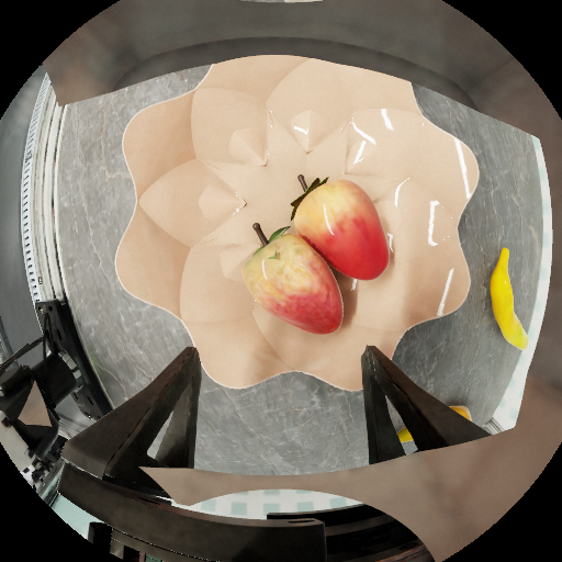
farther from viewpoint the point at (227, 284) vs the pink red fruit near (274, 269)	The point at (227, 284)
farther from viewpoint the small yellow banana near (504, 317) vs the point at (414, 189)	The small yellow banana near (504, 317)
farther from viewpoint the point at (413, 279) vs the point at (453, 393)	The point at (453, 393)
farther from viewpoint the point at (236, 440) vs the point at (86, 273)	The point at (236, 440)
d(the pink red fruit near (274, 269), the small yellow banana near (504, 317))	28.8 centimetres
viewer distance to the point at (121, 101)	14.2 centimetres
the point at (413, 279) to the point at (236, 440) straight line	28.3 centimetres
estimated 3D distance, the point at (227, 284) to the point at (453, 393)	34.6 centimetres
